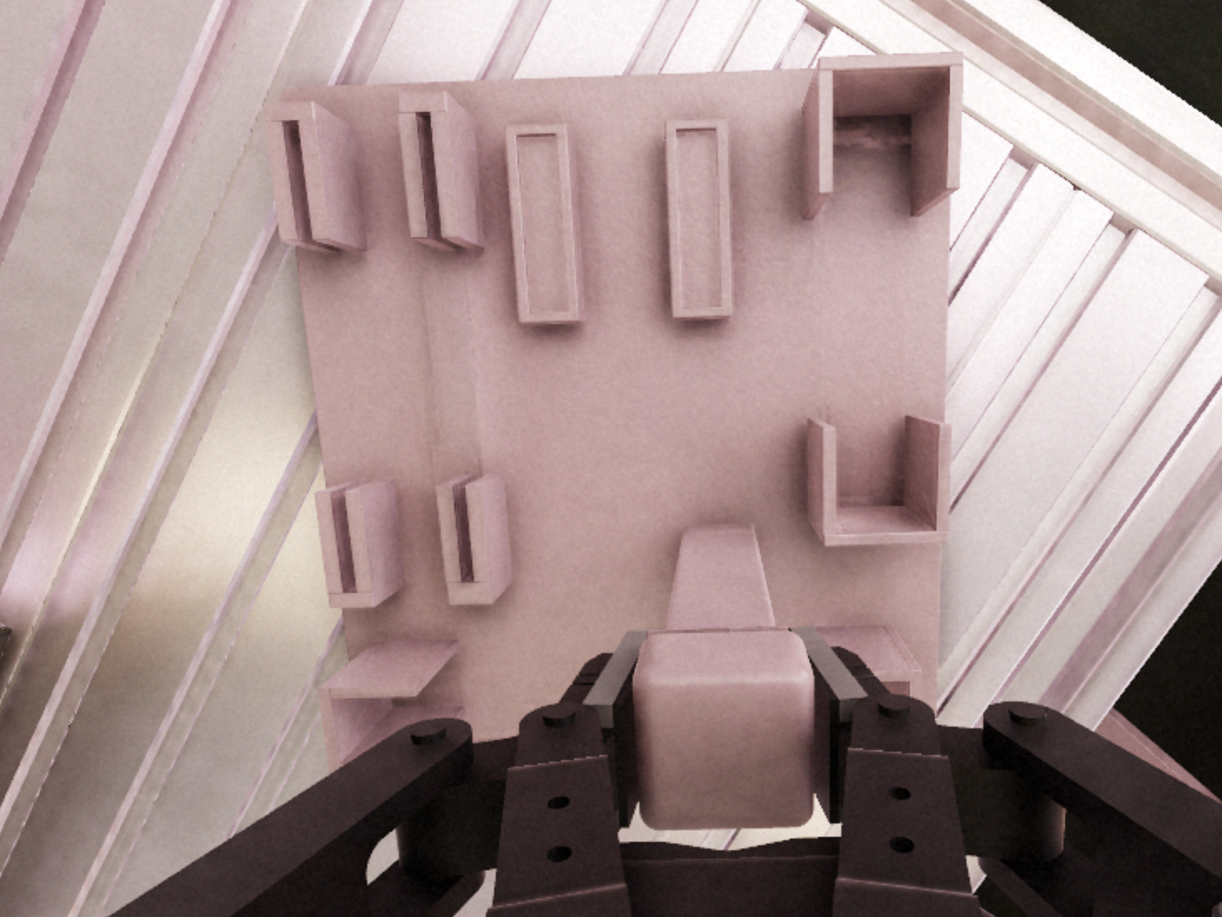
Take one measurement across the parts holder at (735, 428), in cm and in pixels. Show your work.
Physical span ≈ 20.5 cm
Edge pixels: (324, 470), (951, 433)
Span in the image = √((951 - 324)² + (470 - 433)²) = 628 px
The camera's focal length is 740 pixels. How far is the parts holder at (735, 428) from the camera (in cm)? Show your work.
Depth = focal length × physical span / span in the image = 740 × 20.5 / 628 = 24.2 cm
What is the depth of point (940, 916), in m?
0.06
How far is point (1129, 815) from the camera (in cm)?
8.5
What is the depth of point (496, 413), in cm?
24.6
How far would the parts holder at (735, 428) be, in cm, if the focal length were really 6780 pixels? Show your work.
Depth = focal length × physical span / span in the image = 6780 × 20.5 / 628 = 221.3 cm
